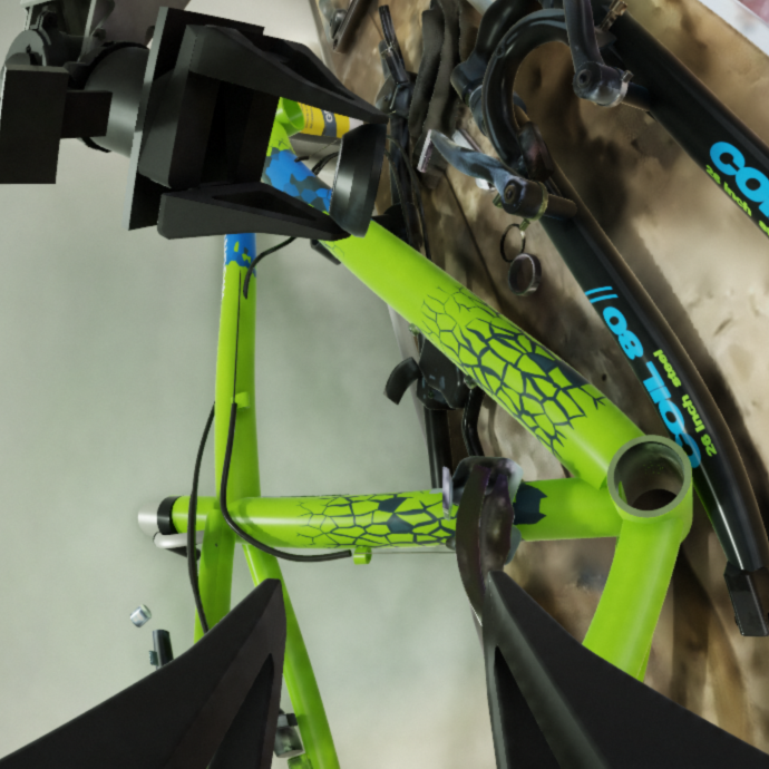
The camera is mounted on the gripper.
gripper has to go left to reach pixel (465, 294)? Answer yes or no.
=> no
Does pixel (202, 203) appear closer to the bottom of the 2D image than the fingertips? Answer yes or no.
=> no
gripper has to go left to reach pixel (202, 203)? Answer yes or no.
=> yes
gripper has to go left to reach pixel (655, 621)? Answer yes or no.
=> no
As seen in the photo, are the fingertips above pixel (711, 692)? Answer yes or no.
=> yes
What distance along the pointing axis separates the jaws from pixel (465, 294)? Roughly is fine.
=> approximately 11 in
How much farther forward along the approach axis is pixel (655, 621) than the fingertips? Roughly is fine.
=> approximately 3 in
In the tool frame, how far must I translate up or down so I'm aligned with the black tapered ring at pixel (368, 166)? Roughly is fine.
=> 3 in up
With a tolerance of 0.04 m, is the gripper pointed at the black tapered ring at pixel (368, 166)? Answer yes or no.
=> no
